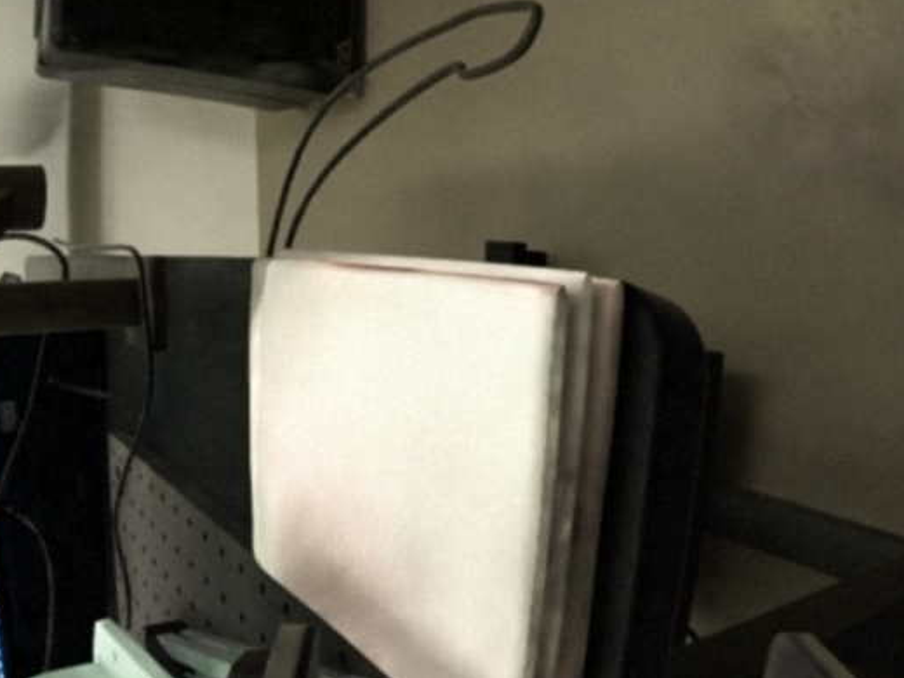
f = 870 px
**What's the camera's distance to the folded white cloth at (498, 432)?**
roughly 204 millimeters

**In the direction the gripper is pointing, how far off is pixel (569, 277)?**
roughly 46 millimeters

**Is pixel (214, 398) positioned to the left or right of the gripper in this frame?**
left

**side-to-side offset of the folded white cloth from fingertips**
left: 5 millimeters

**Could you work out how far sideways the hand needs to shift to line up with pixel (569, 277)?**
right: 10 millimeters

**Please estimate how far pixel (214, 398) lies ahead of the gripper tips along its pointing axis.**
roughly 293 millimeters

